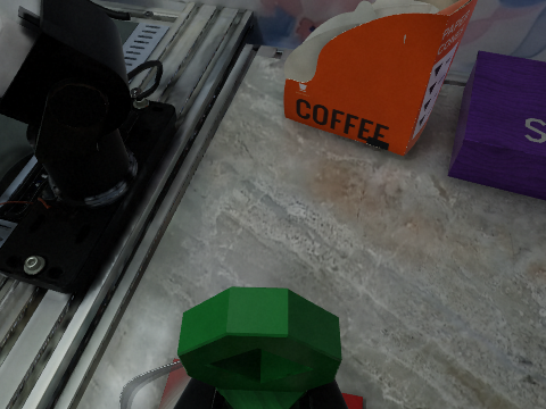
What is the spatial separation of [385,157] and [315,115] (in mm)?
74

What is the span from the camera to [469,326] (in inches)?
12.28

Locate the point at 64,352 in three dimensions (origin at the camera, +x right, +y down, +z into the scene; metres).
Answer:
(-0.144, 0.103, 0.299)

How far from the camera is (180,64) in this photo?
496 millimetres

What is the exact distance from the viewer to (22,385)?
0.288 meters

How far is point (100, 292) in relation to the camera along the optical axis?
327mm

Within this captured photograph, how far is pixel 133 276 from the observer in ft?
1.149

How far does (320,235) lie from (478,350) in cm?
13.4

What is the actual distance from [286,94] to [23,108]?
229 millimetres

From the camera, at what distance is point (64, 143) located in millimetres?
282

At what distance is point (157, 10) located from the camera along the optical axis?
0.565 meters

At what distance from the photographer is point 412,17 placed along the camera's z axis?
0.318m

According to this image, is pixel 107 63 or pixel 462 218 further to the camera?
pixel 462 218

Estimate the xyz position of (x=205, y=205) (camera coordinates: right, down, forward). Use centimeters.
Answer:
(-5.8, 0.0, 37.6)

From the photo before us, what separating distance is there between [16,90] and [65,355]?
0.582 ft

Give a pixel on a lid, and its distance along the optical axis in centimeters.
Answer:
[540, 91], 38.8 centimeters

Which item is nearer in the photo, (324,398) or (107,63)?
(324,398)

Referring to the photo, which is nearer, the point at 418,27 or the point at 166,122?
the point at 418,27
